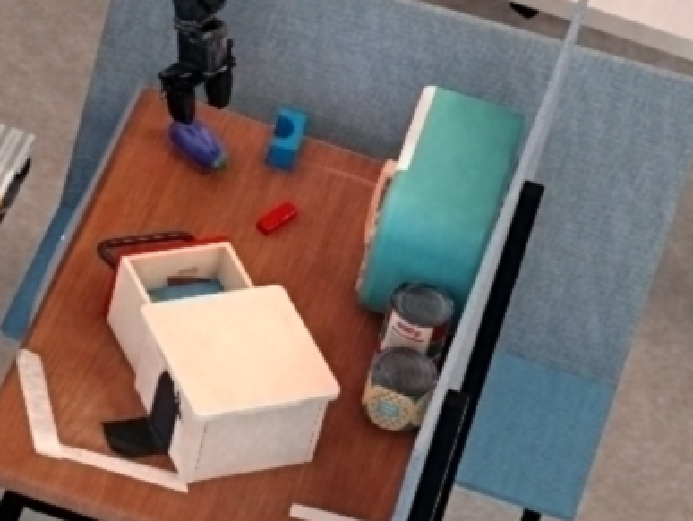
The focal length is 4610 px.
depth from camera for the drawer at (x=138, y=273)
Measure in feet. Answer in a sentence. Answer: Along the camera's viewing axis, the drawer at (x=138, y=273) is 14.6 feet out.
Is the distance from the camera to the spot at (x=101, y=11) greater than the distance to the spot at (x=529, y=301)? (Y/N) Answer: Y
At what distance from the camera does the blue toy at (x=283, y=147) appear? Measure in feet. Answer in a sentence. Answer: The camera's distance to the blue toy at (x=283, y=147) comes out to 15.4 feet.
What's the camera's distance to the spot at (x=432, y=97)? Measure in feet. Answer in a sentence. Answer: In this image, the depth of the spot at (x=432, y=97) is roughly 15.1 feet.
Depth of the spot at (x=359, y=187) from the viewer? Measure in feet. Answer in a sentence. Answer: The spot at (x=359, y=187) lies at roughly 15.5 feet from the camera.
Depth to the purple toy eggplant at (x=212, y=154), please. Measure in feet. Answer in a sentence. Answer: Relative to the camera, the purple toy eggplant at (x=212, y=154) sits at a depth of 15.3 feet.
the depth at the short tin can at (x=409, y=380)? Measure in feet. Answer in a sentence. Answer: The short tin can at (x=409, y=380) appears at a camera distance of 14.6 feet.
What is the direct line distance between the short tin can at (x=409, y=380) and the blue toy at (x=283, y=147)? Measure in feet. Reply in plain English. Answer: Straight-line distance, the short tin can at (x=409, y=380) to the blue toy at (x=283, y=147): 1.2 feet.
